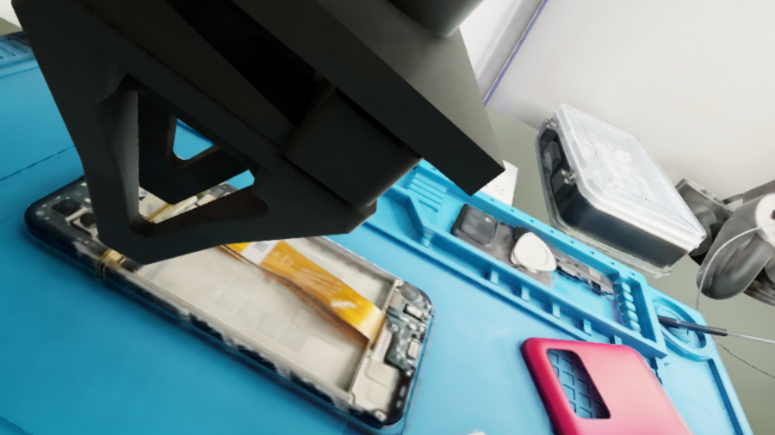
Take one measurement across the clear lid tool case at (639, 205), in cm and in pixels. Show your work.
True size ≈ 14.6 cm
Edges: (535, 151), (704, 239)
Apparent size = sqrt((704 - 535)^2 + (239 - 151)^2) = 191 px
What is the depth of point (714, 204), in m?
0.375
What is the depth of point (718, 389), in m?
0.251
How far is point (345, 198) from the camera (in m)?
0.077
